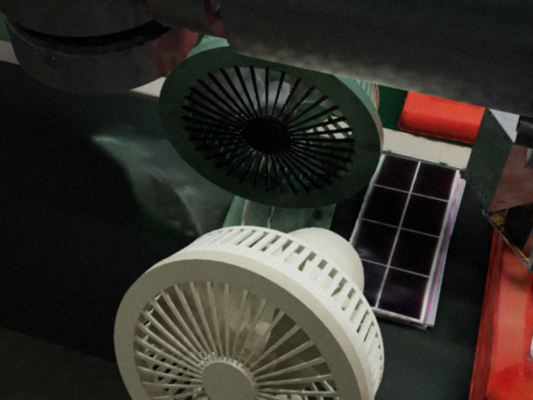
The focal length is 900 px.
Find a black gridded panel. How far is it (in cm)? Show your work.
Pixel: (403, 259)
Edge pixels: (356, 225), (440, 245)
Span in the image = √((440 − 356)² + (245 − 225)²) = 86 px
Actual span ≈ 8.9 cm
Distance from the camera = focal length × actual span / span in the image = 900 × 8.9 / 86 = 93.1 cm
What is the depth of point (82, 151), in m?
1.051
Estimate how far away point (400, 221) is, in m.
0.955
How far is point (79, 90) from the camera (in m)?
0.382
